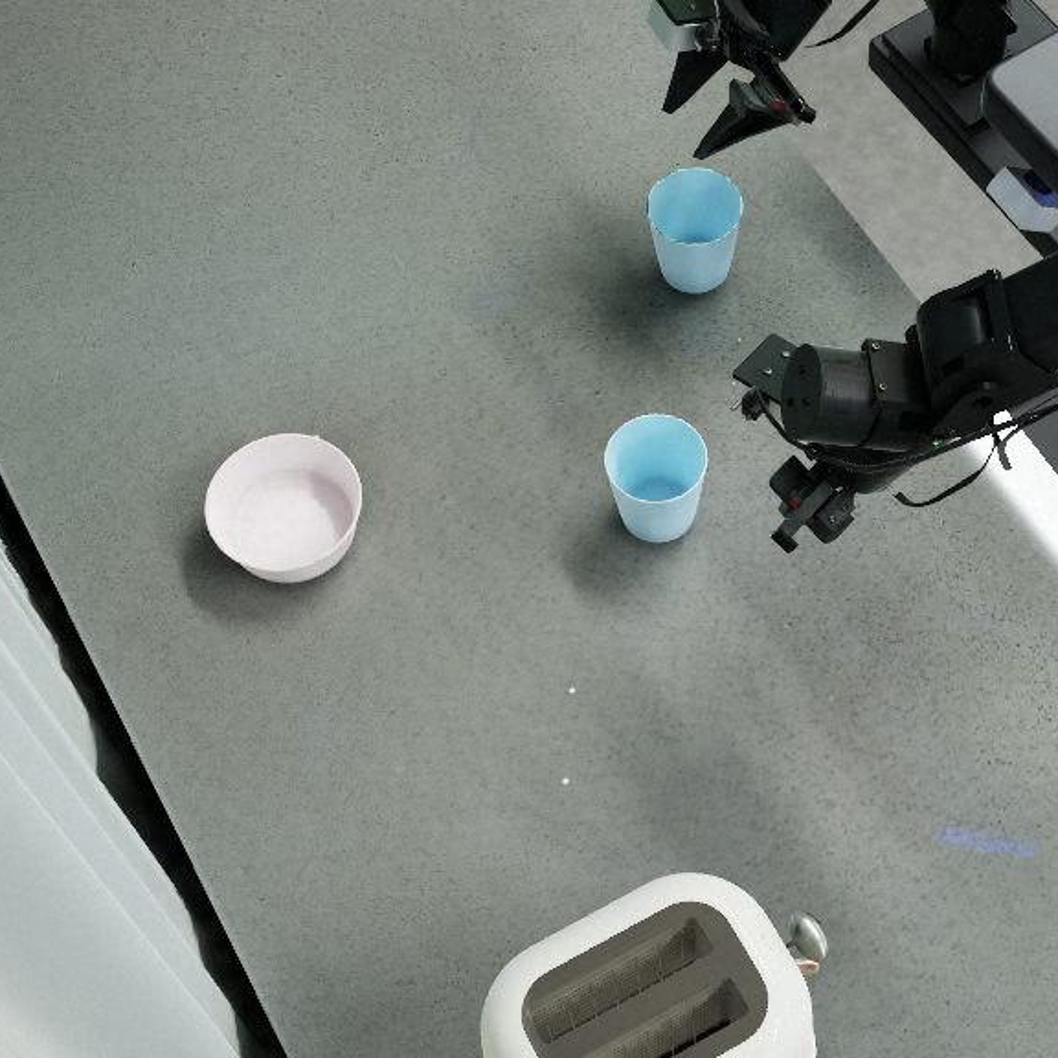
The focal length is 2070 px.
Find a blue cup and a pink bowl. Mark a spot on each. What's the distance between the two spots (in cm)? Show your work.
Blue cup: at (689, 239), depth ≈ 177.4 cm
Pink bowl: at (259, 517), depth ≈ 165.5 cm
Offset across the image ≈ 42.0 cm
Depth offset = 177.4 - 165.5 = 11.9 cm
Distance = √(offset across the image² + depth offset²) = √(42.0² + 11.9²) = 43.7 cm
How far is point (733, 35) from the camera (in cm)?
156.5
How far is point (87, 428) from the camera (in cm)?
170.4
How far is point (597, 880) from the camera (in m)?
1.508
